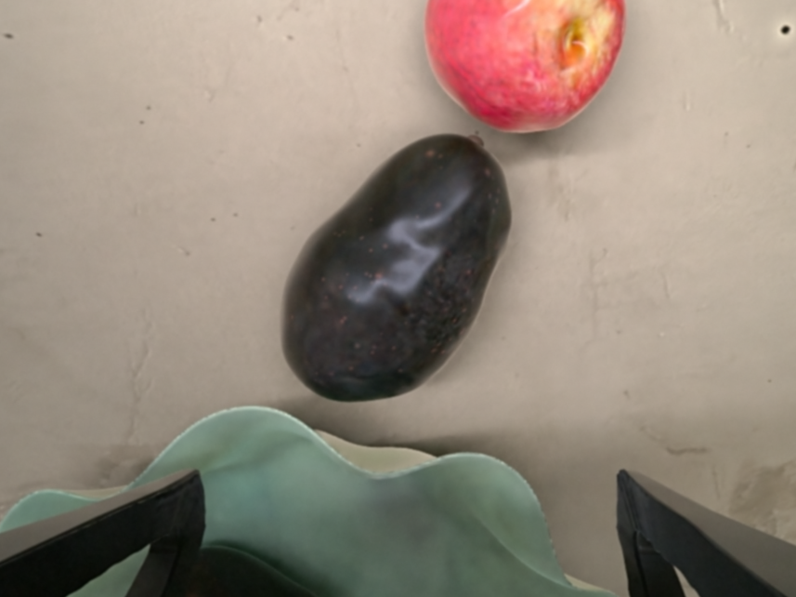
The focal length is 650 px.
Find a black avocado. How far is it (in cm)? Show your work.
Pixel: (409, 299)
Opposite edges: (297, 379), (504, 172)
Apparent size = sqrt((504 - 297)^2 + (379 - 172)^2) = 293 px
Real size: about 8.5 cm
Depth = focal length * real size / apparent size = 650 * 8.5 / 293 = 18.9 cm
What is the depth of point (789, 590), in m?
0.076
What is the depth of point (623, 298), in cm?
24.8
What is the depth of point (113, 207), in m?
0.226
